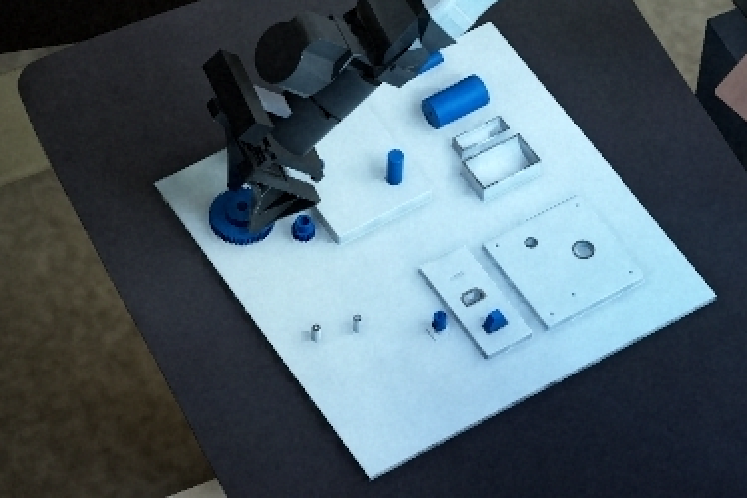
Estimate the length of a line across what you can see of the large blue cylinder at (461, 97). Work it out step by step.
Physical span ≈ 6.6 cm
Opposite edges: (424, 117), (485, 86)
Span in pixels = √((485 − 424)² + (117 − 86)²) = 68 px
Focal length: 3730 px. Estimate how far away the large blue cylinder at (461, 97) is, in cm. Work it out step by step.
Depth = focal length × physical span / span in pixels = 3730 × 6.6 / 68 = 362.0 cm
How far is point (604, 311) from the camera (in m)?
3.466
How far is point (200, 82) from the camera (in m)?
3.630
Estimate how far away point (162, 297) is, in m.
3.475
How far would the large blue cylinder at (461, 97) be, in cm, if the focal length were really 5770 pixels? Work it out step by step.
Depth = focal length × physical span / span in pixels = 5770 × 6.6 / 68 = 560.0 cm
